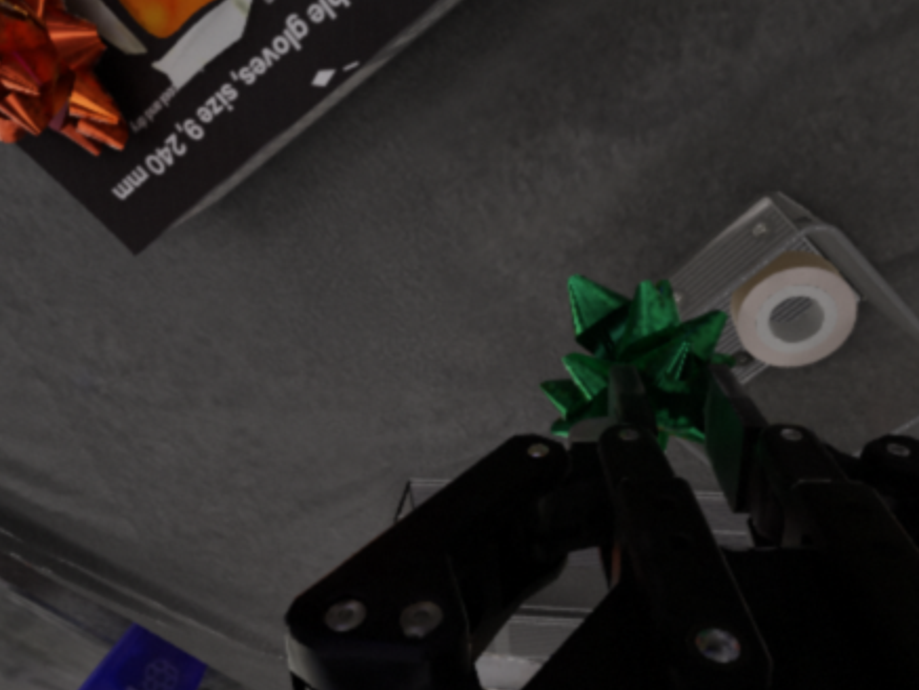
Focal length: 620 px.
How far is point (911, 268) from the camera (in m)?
0.295
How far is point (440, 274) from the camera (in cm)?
31.7
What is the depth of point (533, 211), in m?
0.292
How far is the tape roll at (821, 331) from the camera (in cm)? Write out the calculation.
Real size: about 5.3 cm
Opposite edges: (746, 350), (840, 276)
Apparent size = sqrt((840 - 746)^2 + (350 - 276)^2) = 120 px
Distance = focal length * real size / apparent size = 620 * 5.3 / 120 = 27.4 cm
